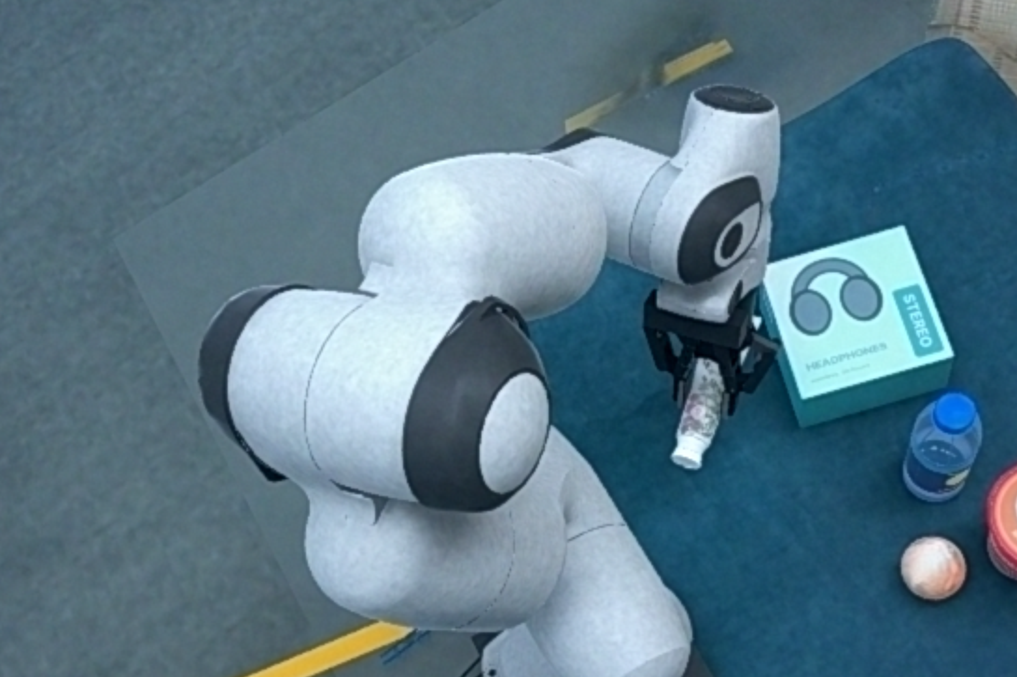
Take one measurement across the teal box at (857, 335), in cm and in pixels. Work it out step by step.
Physical span ≈ 18.2 cm
Edges: (832, 246), (878, 406)
Span in the image = √((878 - 832)² + (406 - 246)²) = 166 px
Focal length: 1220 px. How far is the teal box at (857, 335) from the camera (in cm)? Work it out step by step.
Distance from the camera = focal length × physical span / span in the image = 1220 × 18.2 / 166 = 133.8 cm
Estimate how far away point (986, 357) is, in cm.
135.6
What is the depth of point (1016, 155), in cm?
144.1
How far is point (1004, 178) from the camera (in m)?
1.433
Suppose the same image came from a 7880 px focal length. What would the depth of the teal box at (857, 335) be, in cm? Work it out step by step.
Distance from the camera = focal length × physical span / span in the image = 7880 × 18.2 / 166 = 864.0 cm
